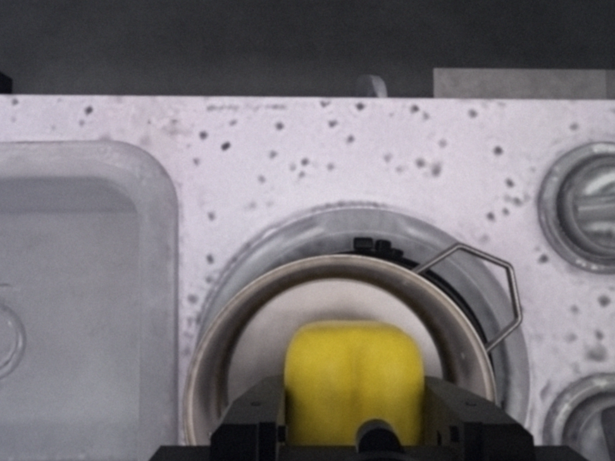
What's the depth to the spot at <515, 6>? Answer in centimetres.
Close to 71.7 centimetres.
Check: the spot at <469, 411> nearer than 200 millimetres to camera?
yes
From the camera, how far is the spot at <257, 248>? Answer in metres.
Looks like 0.182 metres.
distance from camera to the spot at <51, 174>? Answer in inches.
About 7.3 inches from the camera.
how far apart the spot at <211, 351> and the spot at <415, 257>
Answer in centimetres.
approx 8.7 centimetres
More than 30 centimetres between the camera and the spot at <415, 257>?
no
